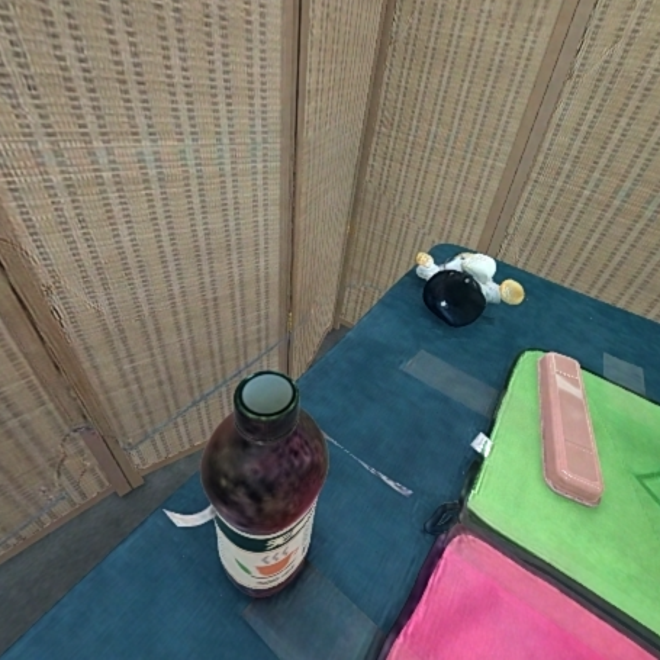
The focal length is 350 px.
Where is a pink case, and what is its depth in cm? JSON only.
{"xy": [562, 454], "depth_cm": 34.6}
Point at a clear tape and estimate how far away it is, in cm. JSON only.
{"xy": [435, 377], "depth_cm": 44.2}
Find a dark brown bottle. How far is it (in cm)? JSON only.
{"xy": [270, 535], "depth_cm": 18.0}
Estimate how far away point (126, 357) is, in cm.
74.3
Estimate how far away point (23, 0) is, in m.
0.398
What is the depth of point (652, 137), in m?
0.763
